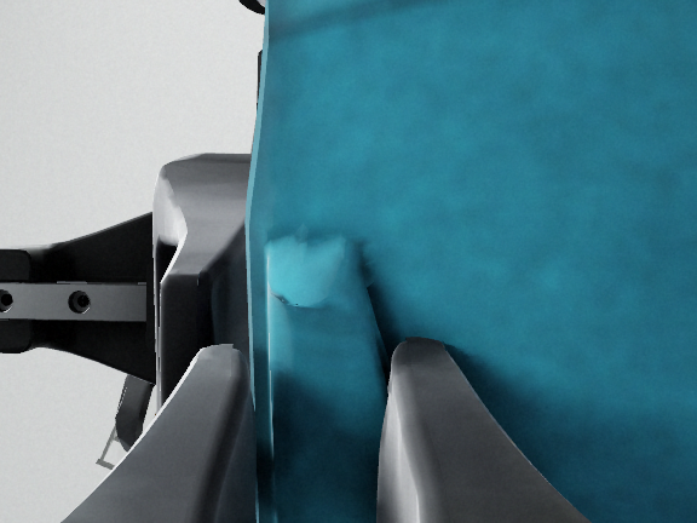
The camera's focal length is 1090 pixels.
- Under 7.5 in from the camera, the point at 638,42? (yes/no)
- yes
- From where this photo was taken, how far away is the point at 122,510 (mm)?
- Somewhere near 83 mm.
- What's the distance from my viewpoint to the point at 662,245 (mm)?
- 108 mm from the camera.
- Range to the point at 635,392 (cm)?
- The depth is 11.4 cm.
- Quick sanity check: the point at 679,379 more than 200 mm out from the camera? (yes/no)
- no
